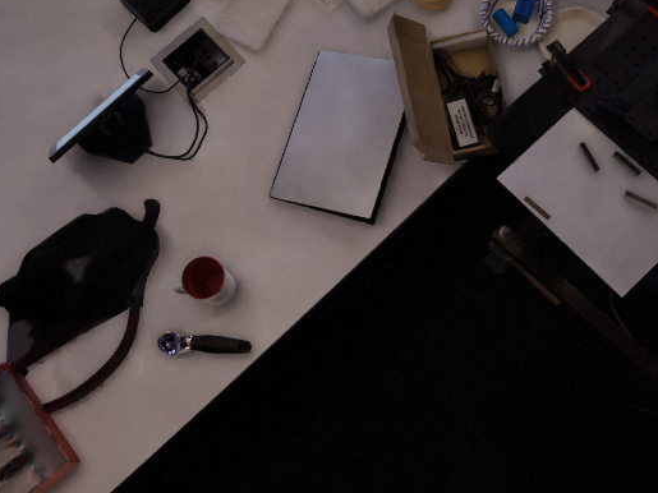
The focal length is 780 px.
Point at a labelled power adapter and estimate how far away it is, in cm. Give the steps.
Position in the image: (464, 116)
Opposite edges: (444, 101), (500, 90)
Size in the image = √((500 - 444)² + (101 - 90)²) = 57 px
Physical size ≈ 11.6 cm
Depth = focal length · physical size / size in the image = 780 · 11.6 / 57 = 158.7 cm
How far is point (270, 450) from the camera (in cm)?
221.3
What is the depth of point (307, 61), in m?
1.710
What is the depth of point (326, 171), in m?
1.591
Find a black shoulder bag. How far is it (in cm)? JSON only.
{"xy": [111, 272], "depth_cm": 158.6}
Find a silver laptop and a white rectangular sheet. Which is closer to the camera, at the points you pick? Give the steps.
Silver laptop: at (348, 123), depth ≈ 161.4 cm
White rectangular sheet: at (615, 196), depth ≈ 139.2 cm
Depths: 139.2 < 161.4
Closer to the camera: white rectangular sheet
